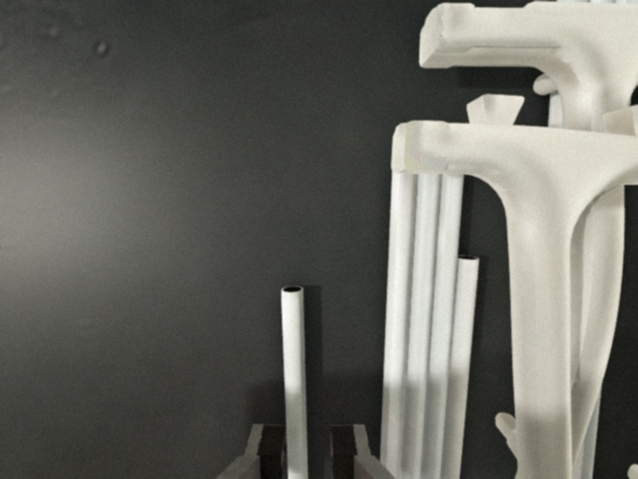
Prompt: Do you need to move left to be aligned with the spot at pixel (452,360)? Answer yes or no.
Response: no

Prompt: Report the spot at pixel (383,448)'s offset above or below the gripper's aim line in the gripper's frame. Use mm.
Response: 14 mm down

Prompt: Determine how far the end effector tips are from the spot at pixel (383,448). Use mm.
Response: 39 mm

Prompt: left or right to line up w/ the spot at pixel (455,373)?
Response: right

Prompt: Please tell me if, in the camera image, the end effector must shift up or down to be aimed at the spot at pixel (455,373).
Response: up

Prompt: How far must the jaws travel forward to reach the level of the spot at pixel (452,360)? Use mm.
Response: 8 mm

